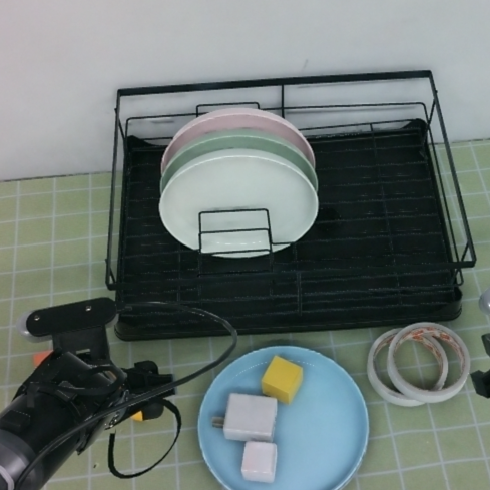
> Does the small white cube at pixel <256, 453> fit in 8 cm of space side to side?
yes
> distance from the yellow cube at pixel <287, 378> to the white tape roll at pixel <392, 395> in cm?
12.1 cm
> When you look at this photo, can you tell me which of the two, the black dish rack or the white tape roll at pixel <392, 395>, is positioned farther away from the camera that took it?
the black dish rack
